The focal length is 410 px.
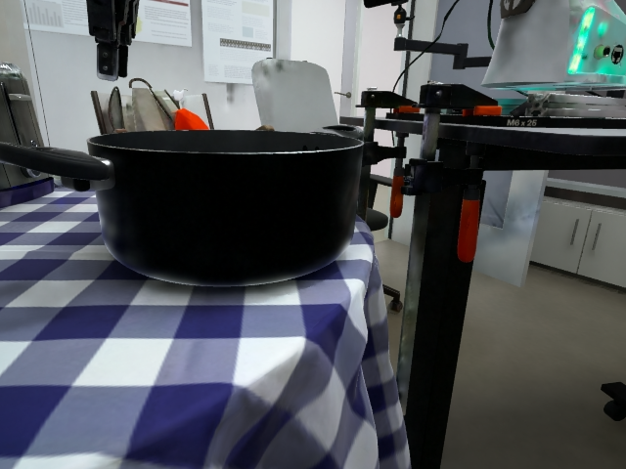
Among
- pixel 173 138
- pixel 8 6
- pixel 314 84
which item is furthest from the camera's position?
pixel 314 84

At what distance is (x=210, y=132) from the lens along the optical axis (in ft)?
1.600

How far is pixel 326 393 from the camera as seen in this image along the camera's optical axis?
0.274 meters

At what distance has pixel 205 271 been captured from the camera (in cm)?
29.4

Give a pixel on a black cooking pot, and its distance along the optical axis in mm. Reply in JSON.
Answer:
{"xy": [296, 214], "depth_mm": 300}

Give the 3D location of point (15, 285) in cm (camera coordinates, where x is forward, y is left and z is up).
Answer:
(30.7, 23.0, -4.0)

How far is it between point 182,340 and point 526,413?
1361 mm

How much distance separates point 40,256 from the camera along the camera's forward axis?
1.190 feet

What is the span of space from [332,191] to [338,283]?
2.98 inches

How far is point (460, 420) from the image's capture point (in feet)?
4.090

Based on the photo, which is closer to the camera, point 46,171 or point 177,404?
point 177,404

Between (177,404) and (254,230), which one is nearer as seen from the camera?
(177,404)

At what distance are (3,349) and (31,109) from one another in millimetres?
477

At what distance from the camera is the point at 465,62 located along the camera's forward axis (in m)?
1.094

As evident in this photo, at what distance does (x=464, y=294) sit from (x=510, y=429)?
0.821 metres

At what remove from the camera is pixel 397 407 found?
1.629 feet

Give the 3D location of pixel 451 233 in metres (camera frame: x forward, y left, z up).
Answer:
(0.612, -0.200, 0.002)

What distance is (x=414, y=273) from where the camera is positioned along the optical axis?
0.526 m
